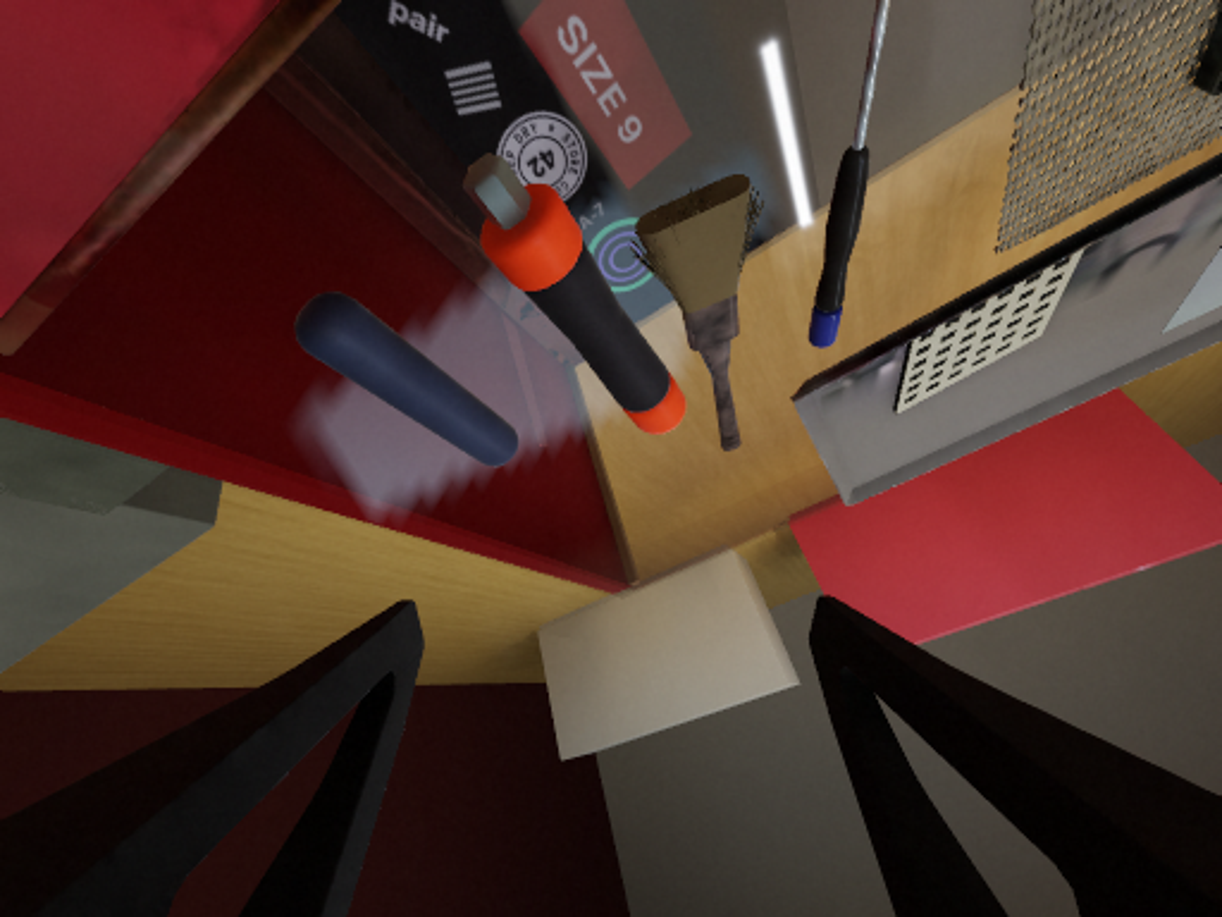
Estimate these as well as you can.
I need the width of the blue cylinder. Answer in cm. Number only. 2.3
